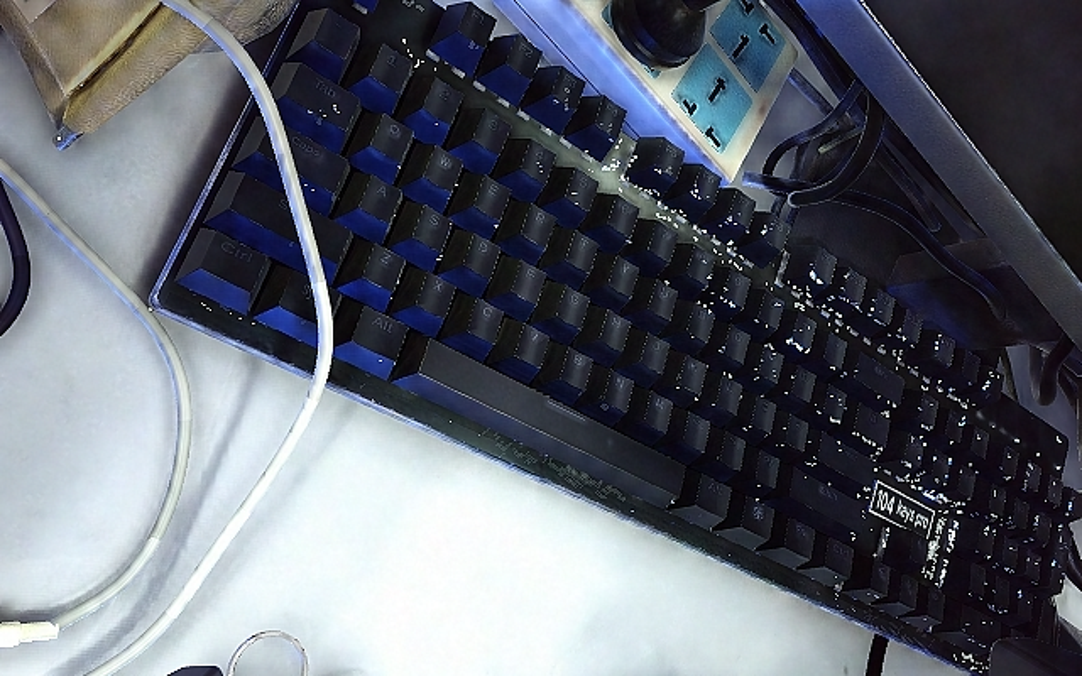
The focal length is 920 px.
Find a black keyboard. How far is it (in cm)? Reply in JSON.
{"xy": [641, 289], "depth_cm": 33.7}
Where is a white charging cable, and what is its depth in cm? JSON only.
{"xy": [114, 663], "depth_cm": 25.3}
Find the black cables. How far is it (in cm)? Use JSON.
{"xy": [10, 227], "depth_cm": 25.7}
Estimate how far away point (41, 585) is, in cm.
25.5
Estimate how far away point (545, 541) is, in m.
0.348
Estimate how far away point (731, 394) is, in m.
0.351
